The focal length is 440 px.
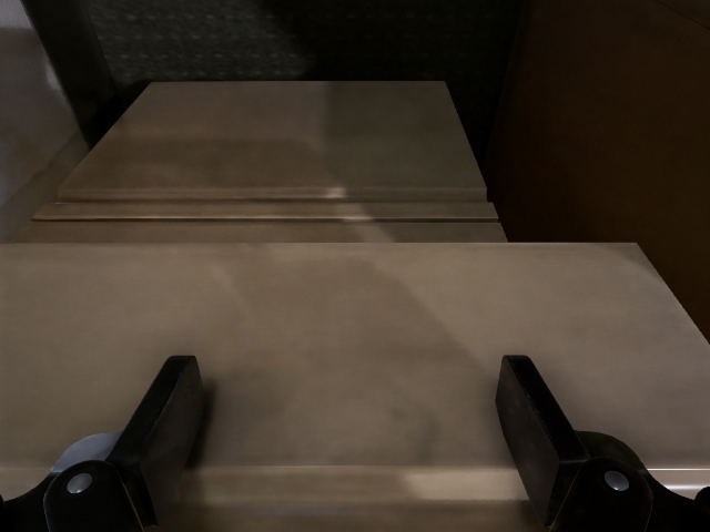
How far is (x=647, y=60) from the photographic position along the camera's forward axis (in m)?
0.302

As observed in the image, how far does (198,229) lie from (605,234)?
0.323 metres

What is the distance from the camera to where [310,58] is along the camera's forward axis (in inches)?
25.34

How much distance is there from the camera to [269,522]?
11.5 cm

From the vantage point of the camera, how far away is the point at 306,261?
177 millimetres

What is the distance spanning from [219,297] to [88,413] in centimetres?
5.4

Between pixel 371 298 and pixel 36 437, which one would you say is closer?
pixel 36 437

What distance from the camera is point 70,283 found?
0.168m

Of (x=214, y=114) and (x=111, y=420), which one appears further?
(x=214, y=114)

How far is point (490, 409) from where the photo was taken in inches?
5.11

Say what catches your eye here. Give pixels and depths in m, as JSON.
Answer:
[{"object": "drawer", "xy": [355, 169], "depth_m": 0.416}]

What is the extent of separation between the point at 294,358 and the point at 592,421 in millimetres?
91

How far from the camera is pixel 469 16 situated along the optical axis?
1.993 ft

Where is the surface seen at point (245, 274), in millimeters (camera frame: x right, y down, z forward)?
(-42, 3, 171)

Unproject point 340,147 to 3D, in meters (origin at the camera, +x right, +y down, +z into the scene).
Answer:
(-0.015, -0.119, 0.446)

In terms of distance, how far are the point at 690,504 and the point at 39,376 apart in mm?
172

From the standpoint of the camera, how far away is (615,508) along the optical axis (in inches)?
3.02

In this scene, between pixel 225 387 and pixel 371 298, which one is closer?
pixel 225 387
